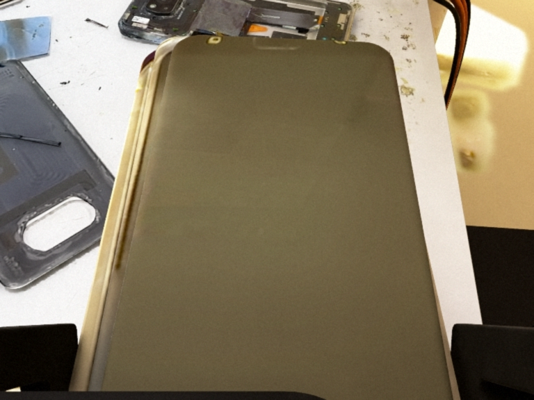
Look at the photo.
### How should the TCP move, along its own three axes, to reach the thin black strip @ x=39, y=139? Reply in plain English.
It's 13.8 centimeters left, 3.8 centimeters up and 20.3 centimeters forward.

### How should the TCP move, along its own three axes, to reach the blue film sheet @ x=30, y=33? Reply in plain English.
It's 17.0 centimeters left, 11.2 centimeters up and 27.4 centimeters forward.

